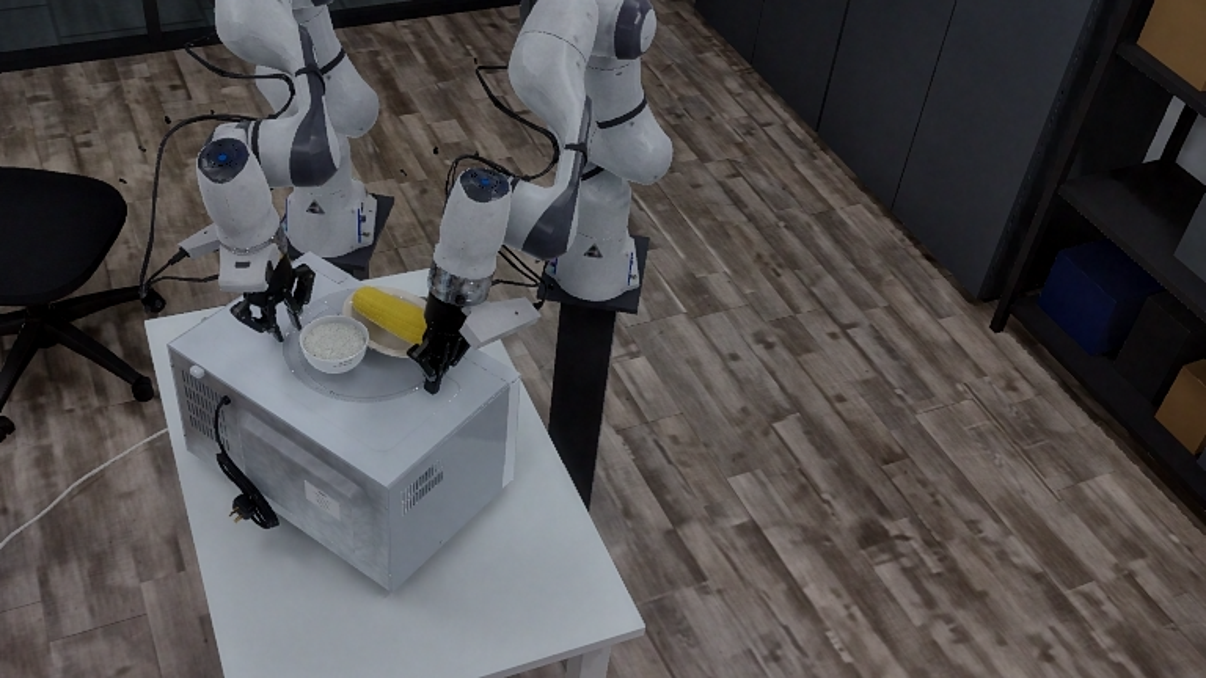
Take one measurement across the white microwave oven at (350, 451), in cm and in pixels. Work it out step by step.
Physical span ≈ 52.4 cm
Edge pixels: (179, 412), (504, 486)
Span in the image = √((504 − 179)² + (486 − 412)²) = 333 px
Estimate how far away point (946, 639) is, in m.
2.873
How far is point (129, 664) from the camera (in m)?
2.631
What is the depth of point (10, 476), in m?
2.961
